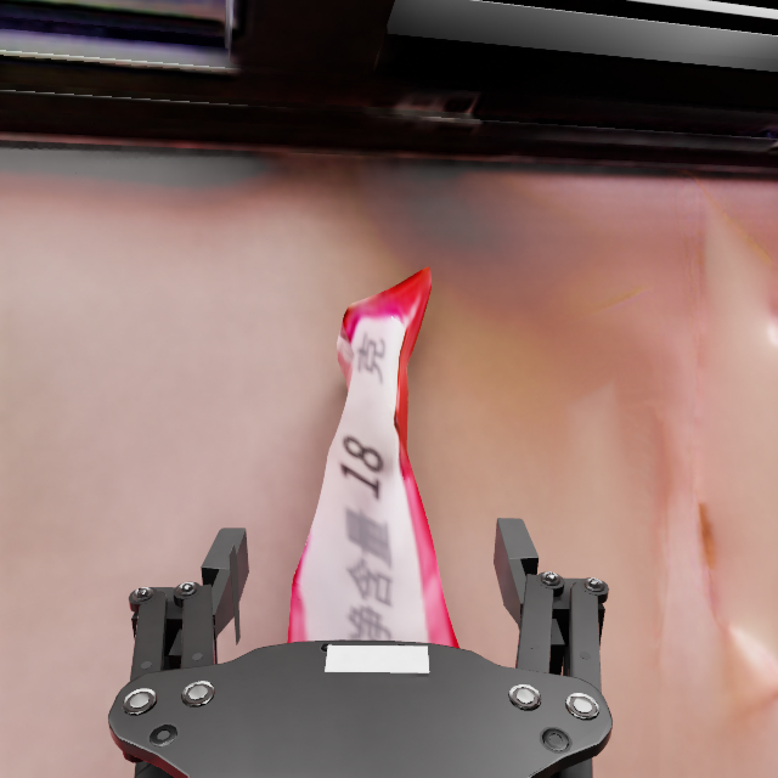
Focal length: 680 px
**Question:** the spot at [584, 40] less than 9.9 centimeters from the end effector fingertips
Return JSON.
**Answer:** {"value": false}

**Question:** the spot at [616, 12] less than 70 centimeters from the end effector fingertips
Return JSON.
**Answer:** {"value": true}

**Question:** the spot at [359, 78] less than 10 centimeters from the end effector fingertips
Return JSON.
**Answer:** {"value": false}

